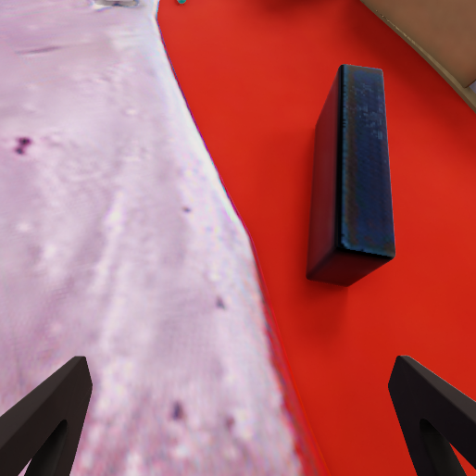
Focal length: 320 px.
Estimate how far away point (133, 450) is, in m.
0.186
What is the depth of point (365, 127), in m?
0.213
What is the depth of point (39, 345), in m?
0.210
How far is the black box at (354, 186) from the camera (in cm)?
23.6
